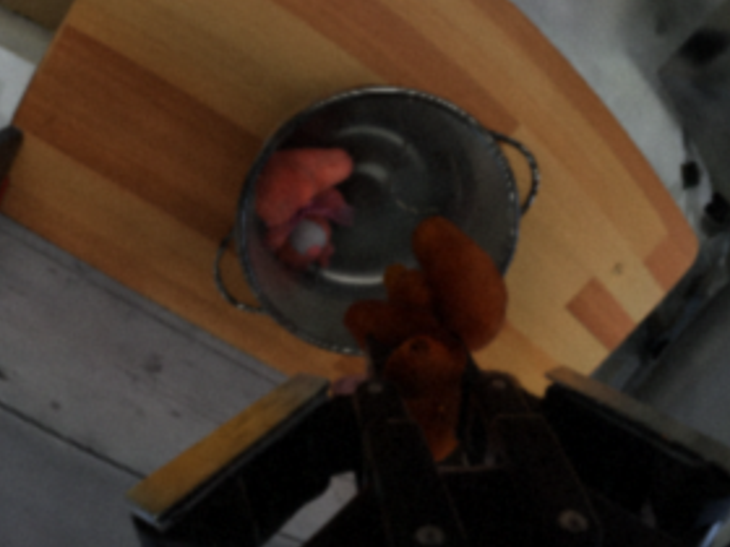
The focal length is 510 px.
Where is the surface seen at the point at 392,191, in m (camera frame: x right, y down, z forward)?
(0.014, -0.043, 0.261)

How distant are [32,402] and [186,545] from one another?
13.3 centimetres

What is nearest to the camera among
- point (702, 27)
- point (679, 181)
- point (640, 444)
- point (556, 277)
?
point (640, 444)

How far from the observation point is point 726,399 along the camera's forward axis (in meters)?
0.492

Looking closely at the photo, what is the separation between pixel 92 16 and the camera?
202mm

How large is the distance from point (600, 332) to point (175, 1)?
328mm

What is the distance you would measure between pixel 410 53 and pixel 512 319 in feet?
0.566

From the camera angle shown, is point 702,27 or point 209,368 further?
point 702,27

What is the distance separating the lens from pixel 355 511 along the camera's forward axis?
8.6 centimetres

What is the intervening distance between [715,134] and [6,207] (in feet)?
3.487

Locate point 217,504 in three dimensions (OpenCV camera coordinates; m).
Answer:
(-0.026, 0.041, 0.081)

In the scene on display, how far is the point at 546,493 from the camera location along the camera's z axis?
3.21 inches

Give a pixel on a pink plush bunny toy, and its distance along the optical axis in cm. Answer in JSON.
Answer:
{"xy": [308, 175], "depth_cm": 22.2}

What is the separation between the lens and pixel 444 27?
23.3 cm

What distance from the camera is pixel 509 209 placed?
21.2 centimetres

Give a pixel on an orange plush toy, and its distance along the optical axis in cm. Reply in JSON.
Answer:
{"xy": [413, 316], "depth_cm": 16.0}

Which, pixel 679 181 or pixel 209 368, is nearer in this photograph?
pixel 209 368

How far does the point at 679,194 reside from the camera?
957 millimetres

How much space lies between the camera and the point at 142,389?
0.212 m
